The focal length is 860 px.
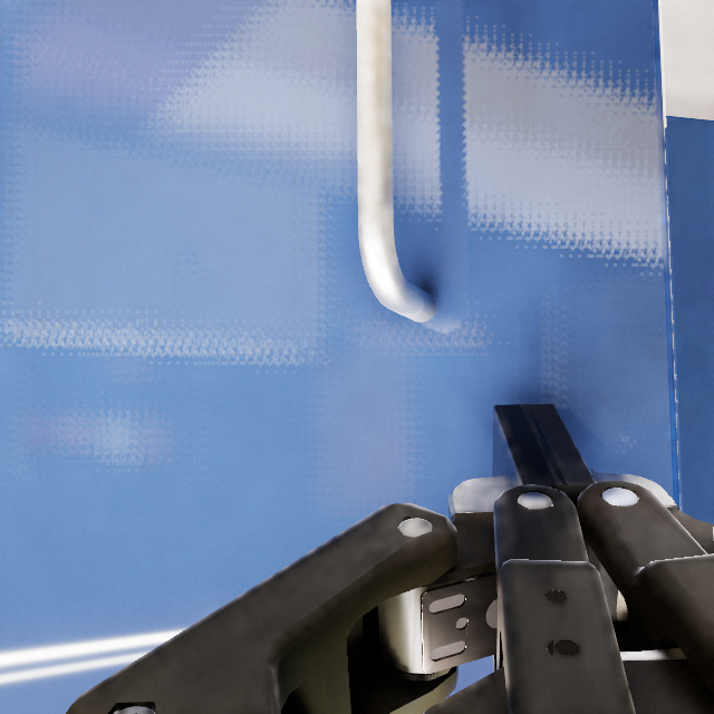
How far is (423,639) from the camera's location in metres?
0.12

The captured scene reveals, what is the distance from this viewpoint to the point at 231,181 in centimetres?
21.2

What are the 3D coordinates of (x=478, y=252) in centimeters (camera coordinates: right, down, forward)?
(2.6, -2.3, 18.6)

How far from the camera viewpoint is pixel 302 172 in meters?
0.20

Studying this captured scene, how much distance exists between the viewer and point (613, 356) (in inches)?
6.79

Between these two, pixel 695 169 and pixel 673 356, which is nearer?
pixel 673 356

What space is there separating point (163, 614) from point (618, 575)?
12.9cm

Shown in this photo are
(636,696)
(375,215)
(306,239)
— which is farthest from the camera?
(306,239)

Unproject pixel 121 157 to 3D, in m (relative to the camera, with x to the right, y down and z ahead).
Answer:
(-0.062, -0.053, 0.226)

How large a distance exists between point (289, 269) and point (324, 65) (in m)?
0.05

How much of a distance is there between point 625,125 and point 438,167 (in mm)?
40

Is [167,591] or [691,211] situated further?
[691,211]

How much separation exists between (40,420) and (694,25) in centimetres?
90.5

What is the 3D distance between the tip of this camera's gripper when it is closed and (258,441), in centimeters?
6.3

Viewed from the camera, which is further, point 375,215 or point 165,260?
point 165,260

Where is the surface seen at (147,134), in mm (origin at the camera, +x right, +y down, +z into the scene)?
(-55, -58, 224)

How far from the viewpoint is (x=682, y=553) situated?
0.11 m

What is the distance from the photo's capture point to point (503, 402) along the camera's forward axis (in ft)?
0.59

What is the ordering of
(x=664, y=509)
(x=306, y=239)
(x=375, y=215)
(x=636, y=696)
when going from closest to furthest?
(x=636, y=696), (x=664, y=509), (x=375, y=215), (x=306, y=239)

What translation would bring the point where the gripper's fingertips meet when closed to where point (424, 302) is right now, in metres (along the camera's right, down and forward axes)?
(-0.019, -0.030, 0.009)

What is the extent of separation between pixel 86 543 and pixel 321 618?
13.2 centimetres

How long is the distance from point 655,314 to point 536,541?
0.07m

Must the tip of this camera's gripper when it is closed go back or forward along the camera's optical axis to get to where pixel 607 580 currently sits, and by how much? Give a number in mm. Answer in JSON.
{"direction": "back", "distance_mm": 48}

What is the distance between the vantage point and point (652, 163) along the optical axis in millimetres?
174

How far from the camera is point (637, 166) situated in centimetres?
17.5

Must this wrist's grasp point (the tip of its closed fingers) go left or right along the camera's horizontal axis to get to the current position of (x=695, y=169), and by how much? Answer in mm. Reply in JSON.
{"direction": "right", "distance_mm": 153}

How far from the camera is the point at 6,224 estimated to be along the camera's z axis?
239 millimetres
